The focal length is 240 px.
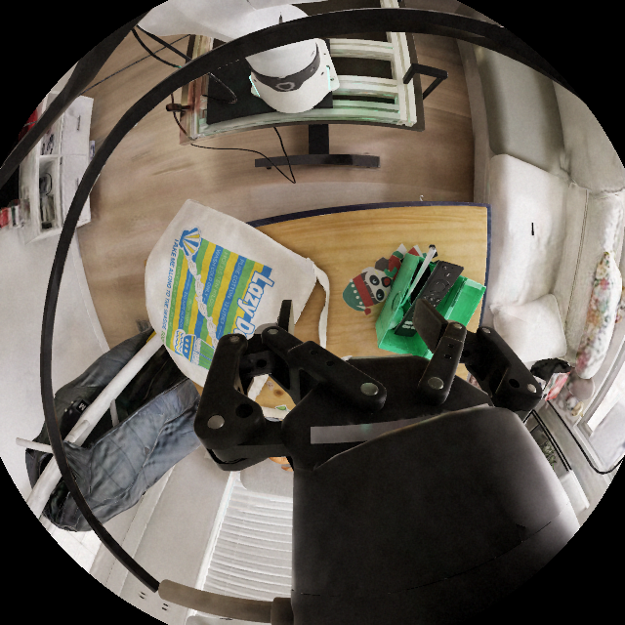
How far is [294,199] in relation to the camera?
1.156m

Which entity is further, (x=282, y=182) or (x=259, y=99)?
(x=282, y=182)

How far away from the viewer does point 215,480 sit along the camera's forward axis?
1198 mm

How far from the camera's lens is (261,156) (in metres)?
1.060

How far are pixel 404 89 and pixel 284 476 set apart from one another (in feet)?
5.394

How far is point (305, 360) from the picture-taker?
3.44 inches

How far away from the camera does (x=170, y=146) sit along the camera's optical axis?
3.355 ft

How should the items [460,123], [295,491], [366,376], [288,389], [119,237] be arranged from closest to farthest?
[295,491] < [366,376] < [288,389] < [460,123] < [119,237]

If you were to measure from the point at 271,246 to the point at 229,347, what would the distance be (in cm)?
25.4

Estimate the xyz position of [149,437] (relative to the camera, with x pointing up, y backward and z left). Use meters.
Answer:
(-0.299, -0.415, 0.387)

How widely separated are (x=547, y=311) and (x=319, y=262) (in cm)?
135.0

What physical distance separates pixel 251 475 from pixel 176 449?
0.791m

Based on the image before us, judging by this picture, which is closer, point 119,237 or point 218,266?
point 218,266

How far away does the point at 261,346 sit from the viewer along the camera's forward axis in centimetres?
11.1

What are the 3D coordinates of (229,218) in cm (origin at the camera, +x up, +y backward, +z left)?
(14.0, -31.8, 12.4)

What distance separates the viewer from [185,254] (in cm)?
33.8

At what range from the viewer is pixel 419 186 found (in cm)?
106.2
